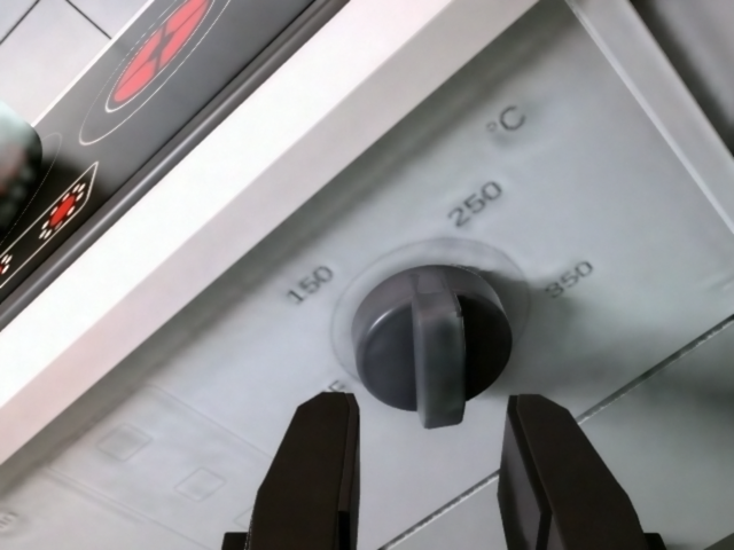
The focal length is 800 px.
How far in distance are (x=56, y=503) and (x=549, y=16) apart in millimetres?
182

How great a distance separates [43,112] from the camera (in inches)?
16.73

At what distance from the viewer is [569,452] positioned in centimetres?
14.4

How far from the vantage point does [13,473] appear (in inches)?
8.54

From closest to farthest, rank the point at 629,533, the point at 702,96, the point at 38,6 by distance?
the point at 629,533
the point at 702,96
the point at 38,6

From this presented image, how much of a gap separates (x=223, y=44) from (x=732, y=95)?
13.5 cm

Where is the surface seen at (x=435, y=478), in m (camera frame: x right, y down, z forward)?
(0.021, 0.062, 0.243)

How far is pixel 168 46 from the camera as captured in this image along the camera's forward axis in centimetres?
28.0

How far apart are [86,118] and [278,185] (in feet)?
0.557

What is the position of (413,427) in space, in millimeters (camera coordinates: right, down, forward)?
(13, 44, 229)

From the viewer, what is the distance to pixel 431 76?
0.518ft

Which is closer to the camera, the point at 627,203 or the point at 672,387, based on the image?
the point at 627,203

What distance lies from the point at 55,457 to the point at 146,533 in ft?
0.132

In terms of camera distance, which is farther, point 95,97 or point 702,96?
point 95,97

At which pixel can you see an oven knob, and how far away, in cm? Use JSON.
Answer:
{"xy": [405, 336], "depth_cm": 19.1}

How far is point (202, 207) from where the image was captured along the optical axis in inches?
6.91

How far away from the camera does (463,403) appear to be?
0.632ft

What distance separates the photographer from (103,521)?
0.233 m
